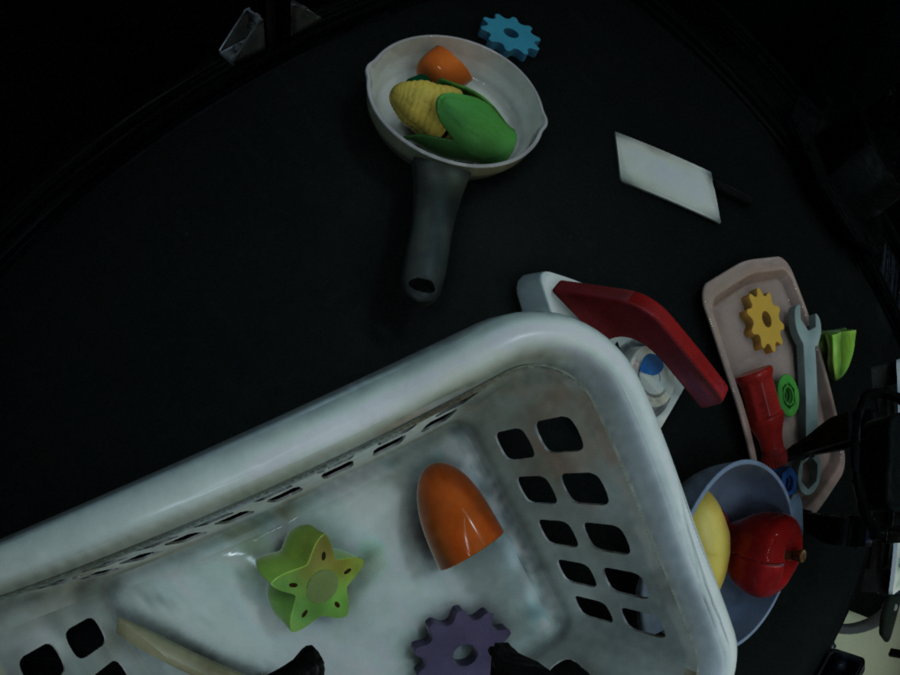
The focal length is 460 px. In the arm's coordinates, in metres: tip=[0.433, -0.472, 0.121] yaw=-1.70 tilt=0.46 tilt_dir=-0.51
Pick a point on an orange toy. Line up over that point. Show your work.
Orange toy: at (441, 515)
Where the gripper would land: (366, 560)
Error right in the image ≈ 0.031 m
Error up in the image ≈ 0.026 m
Image right, in the arm's axes = (cos(yaw), sin(yaw)) = (cos(-1.70), sin(-1.70)) = (-0.129, -0.992)
Image up, in the arm's axes = (-sin(yaw), cos(yaw)) = (0.992, -0.129)
Move = error right * image right + error up * image up = 0.031 * (-0.129, -0.992) + 0.026 * (0.992, -0.129) = (0.022, -0.034) m
Goal = tip + move = (0.433, -0.472) + (0.022, -0.034) = (0.455, -0.506) m
Length of the move = sqrt(0.022^2 + (-0.034)^2) = 0.040 m
Already lined up (within 0.02 m)? 0.040 >= 0.02, so no
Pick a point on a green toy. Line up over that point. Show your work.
Green toy: at (322, 589)
Where the gripper would land: (366, 560)
Error right in the image ≈ -0.022 m
Error up in the image ≈ -0.007 m
Image right, in the arm's axes = (cos(yaw), sin(yaw)) = (cos(-1.70), sin(-1.70)) = (-0.129, -0.992)
Image up, in the arm's axes = (-sin(yaw), cos(yaw)) = (0.992, -0.129)
Move = error right * image right + error up * image up = -0.022 * (-0.129, -0.992) + (-0.007) * (0.992, -0.129) = (-0.004, 0.023) m
Goal = tip + move = (0.433, -0.472) + (-0.004, 0.023) = (0.429, -0.449) m
Length of the move = sqrt((-0.004)^2 + 0.023^2) = 0.023 m
Already lined up (within 0.02 m)? 0.023 >= 0.02, so no
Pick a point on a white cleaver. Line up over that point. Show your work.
White cleaver: at (698, 187)
Where the gripper would land: (366, 560)
Error right in the image ≈ 0.268 m
Error up in the image ≈ 0.257 m
Image right, in the arm's axes = (cos(yaw), sin(yaw)) = (cos(-1.70), sin(-1.70)) = (-0.129, -0.992)
Image up, in the arm's axes = (-sin(yaw), cos(yaw)) = (0.992, -0.129)
Move = error right * image right + error up * image up = 0.268 * (-0.129, -0.992) + 0.257 * (0.992, -0.129) = (0.220, -0.299) m
Goal = tip + move = (0.433, -0.472) + (0.220, -0.299) = (0.653, -0.771) m
Length of the move = sqrt(0.220^2 + (-0.299)^2) = 0.371 m
Already lined up (within 0.02 m)? 0.371 >= 0.02, so no
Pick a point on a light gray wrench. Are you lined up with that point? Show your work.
Light gray wrench: at (807, 413)
Where the gripper would land: (366, 560)
Error right in the image ≈ 0.355 m
Error up in the image ≈ 0.063 m
Image right, in the arm's axes = (cos(yaw), sin(yaw)) = (cos(-1.70), sin(-1.70)) = (-0.129, -0.992)
Image up, in the arm's axes = (-sin(yaw), cos(yaw)) = (0.992, -0.129)
Move = error right * image right + error up * image up = 0.355 * (-0.129, -0.992) + 0.063 * (0.992, -0.129) = (0.017, -0.360) m
Goal = tip + move = (0.433, -0.472) + (0.017, -0.360) = (0.450, -0.832) m
Length of the move = sqrt(0.017^2 + (-0.360)^2) = 0.360 m
Lined up (within 0.02 m)? 0.360 >= 0.02, so no
